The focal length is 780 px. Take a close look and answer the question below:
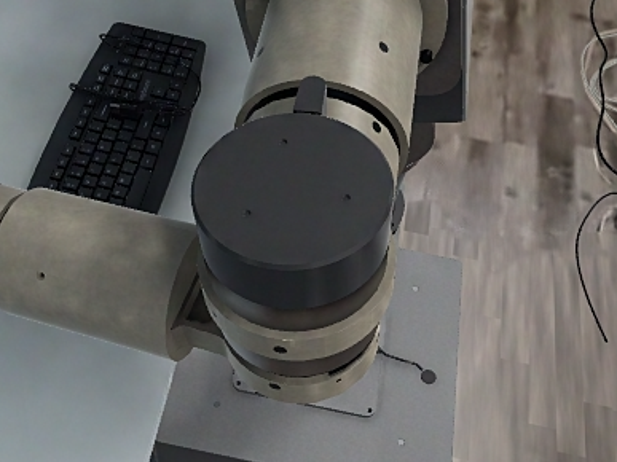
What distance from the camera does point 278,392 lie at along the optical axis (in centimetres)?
50.2

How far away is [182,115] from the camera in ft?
3.35

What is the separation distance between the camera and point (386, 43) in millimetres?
523

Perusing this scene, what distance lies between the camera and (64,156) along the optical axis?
947 mm

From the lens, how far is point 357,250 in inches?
15.39

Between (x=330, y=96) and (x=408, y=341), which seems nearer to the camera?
(x=330, y=96)

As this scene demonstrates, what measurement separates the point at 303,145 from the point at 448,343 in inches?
43.40

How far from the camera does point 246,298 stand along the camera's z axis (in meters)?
0.42

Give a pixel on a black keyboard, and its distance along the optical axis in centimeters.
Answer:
(149, 148), 97.6 centimeters

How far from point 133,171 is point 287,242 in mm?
602

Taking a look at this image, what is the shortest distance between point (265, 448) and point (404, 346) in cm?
32.9

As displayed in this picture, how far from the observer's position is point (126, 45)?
1072 millimetres

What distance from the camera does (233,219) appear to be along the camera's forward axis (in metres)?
0.40

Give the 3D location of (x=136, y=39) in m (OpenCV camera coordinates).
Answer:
(-0.239, -0.266, 1.082)

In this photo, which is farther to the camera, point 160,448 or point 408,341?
point 408,341

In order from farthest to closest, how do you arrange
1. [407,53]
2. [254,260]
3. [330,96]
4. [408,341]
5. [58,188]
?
[408,341]
[58,188]
[407,53]
[330,96]
[254,260]

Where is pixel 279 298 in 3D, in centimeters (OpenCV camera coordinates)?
(-1.5, 3.5, 40.6)

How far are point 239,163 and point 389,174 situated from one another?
0.265 feet
